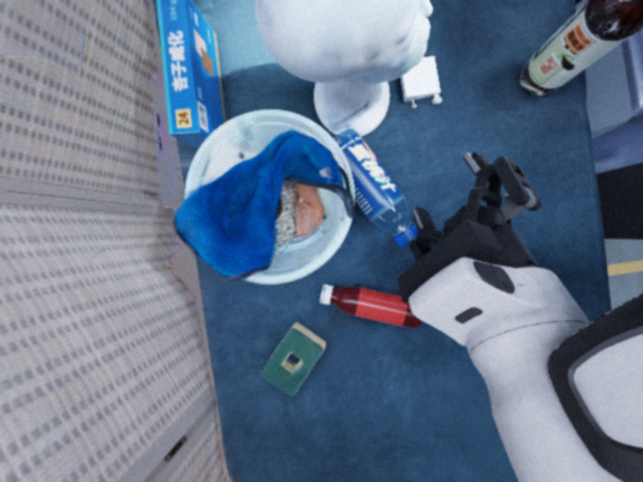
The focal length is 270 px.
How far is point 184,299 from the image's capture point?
2.099ft

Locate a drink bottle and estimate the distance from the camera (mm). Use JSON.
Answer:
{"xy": [564, 51], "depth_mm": 343}

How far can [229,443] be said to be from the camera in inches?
20.80

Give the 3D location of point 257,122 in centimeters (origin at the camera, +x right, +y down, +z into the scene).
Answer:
(-9.7, -18.1, 41.8)

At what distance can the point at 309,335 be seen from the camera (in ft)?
1.580

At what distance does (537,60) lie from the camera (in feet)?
1.272

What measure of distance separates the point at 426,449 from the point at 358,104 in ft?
1.987

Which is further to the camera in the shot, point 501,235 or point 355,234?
point 355,234

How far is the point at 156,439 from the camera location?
425 mm

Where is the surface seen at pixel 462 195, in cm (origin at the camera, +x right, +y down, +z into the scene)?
(24.3, -7.7, 45.8)

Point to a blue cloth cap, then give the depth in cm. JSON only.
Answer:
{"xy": [251, 189], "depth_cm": 42.1}

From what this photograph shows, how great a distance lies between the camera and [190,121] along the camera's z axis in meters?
0.417

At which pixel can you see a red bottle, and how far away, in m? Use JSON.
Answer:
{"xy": [368, 308], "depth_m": 0.436}

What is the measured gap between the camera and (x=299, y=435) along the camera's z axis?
50.9 centimetres

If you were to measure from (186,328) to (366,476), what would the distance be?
1.497 ft

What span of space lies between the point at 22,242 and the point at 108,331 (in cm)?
18.1

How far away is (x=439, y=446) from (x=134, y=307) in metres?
0.607

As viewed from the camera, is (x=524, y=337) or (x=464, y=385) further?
(x=464, y=385)

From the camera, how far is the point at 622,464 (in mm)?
121

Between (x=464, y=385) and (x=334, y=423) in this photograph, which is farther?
(x=334, y=423)
